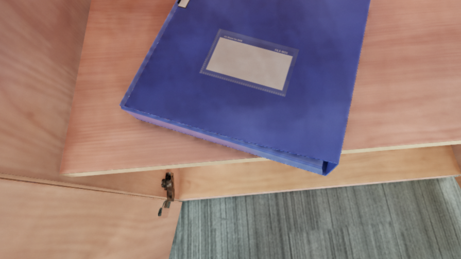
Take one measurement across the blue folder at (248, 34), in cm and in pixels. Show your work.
Real size ≈ 23.4 cm
Edges: (170, 11), (357, 67)
Apparent size = √((357 − 170)² + (67 − 11)²) = 195 px
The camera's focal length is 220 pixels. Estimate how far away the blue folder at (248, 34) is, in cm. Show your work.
Distance = focal length × real size ÷ apparent size = 220 × 23.4 ÷ 195 = 26.4 cm
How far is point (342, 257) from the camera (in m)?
0.653
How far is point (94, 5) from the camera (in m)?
0.321
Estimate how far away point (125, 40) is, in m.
0.302
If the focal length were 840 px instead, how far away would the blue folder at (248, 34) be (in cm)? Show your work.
Distance = focal length × real size ÷ apparent size = 840 × 23.4 ÷ 195 = 100.8 cm
